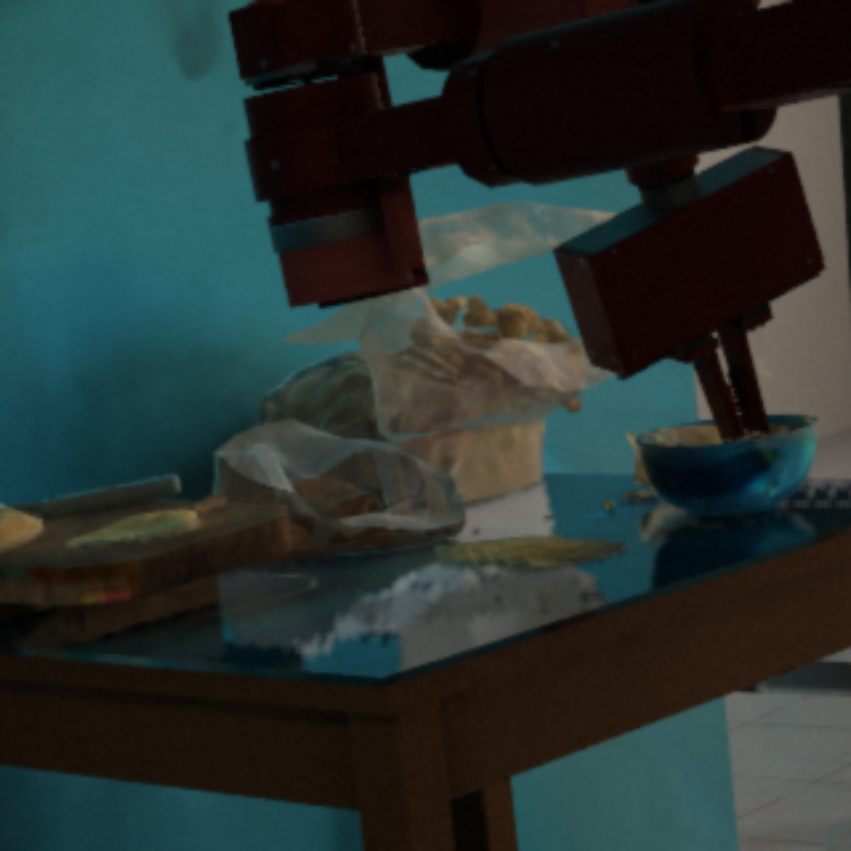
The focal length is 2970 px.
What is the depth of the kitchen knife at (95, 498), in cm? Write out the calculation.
Actual size ≈ 9.3 cm
Opposite edges: (39, 510), (178, 482)
Size in the image = √((178 − 39)² + (510 − 482)²) = 142 px
Distance from the camera = focal length × actual size ÷ size in the image = 2970 × 9.3 ÷ 142 = 194.5 cm
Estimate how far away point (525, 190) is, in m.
2.46
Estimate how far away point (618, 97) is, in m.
1.36
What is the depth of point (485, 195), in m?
2.42
